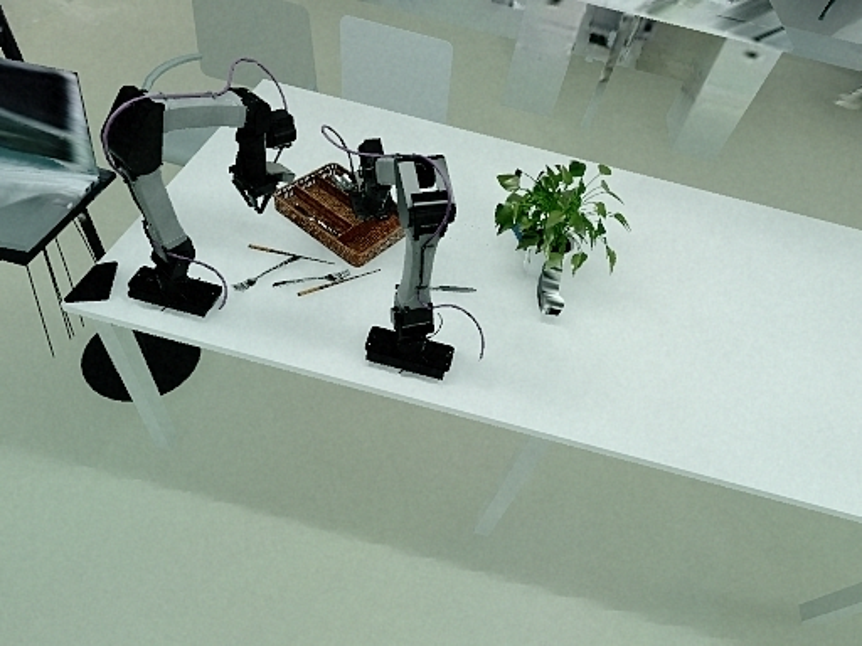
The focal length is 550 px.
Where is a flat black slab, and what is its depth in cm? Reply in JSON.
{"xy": [90, 286], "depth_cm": 126.7}
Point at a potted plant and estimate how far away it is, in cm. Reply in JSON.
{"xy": [553, 248], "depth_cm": 145.6}
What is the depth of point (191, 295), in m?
1.256
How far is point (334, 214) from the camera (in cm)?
150.9
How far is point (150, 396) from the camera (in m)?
1.588
